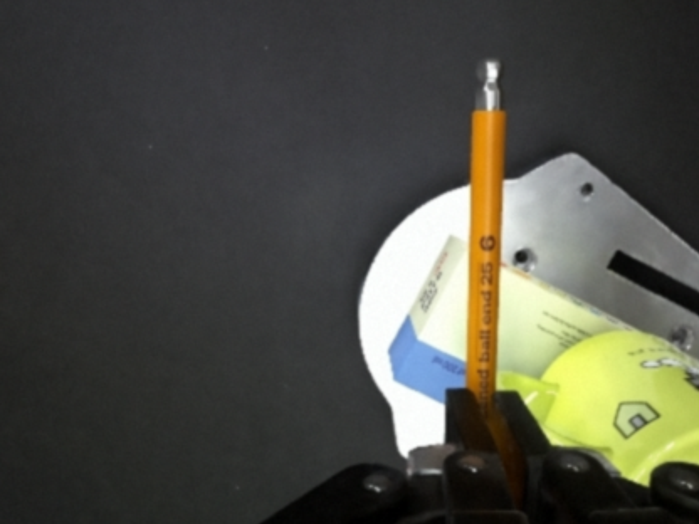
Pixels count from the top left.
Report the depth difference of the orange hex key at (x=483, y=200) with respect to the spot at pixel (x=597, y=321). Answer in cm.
-15.4 cm
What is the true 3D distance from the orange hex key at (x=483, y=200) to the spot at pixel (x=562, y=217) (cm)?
20.2 cm
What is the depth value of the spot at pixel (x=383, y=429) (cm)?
38.7 cm
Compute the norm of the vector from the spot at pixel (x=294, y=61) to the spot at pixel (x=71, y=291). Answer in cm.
17.5 cm
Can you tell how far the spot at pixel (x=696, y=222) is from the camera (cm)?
36.1 cm
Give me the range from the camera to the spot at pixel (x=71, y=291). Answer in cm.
36.8 cm
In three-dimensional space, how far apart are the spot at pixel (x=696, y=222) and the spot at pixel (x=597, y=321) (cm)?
10.5 cm
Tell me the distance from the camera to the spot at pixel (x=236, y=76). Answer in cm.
34.3 cm
